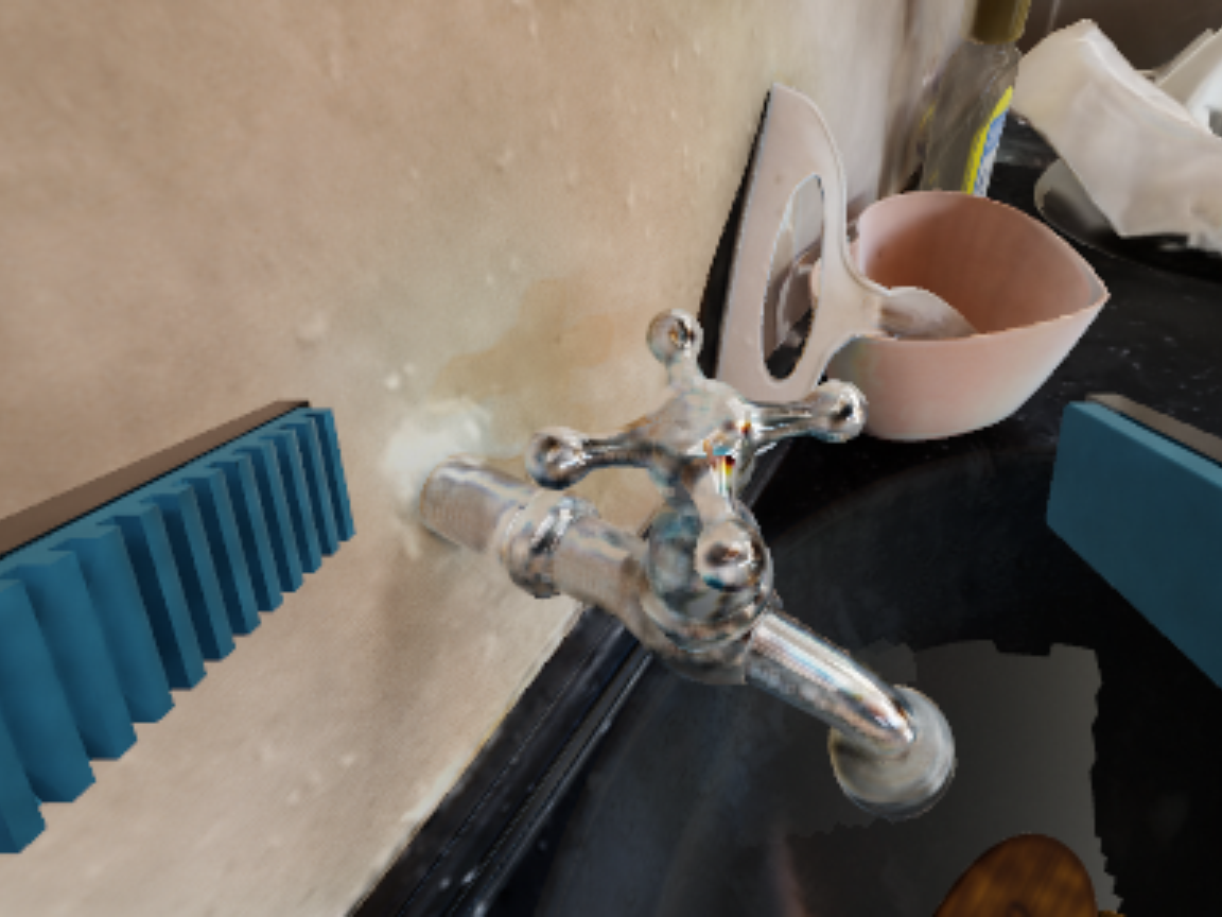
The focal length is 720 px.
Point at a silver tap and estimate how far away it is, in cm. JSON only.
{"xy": [755, 647], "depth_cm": 13.9}
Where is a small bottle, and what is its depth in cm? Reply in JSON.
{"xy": [978, 100], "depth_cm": 35.5}
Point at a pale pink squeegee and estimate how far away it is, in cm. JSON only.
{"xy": [774, 157], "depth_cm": 25.4}
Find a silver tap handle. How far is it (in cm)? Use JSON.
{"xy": [708, 453], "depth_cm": 9.6}
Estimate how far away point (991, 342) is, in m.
0.28
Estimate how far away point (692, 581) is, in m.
0.12
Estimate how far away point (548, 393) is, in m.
0.20
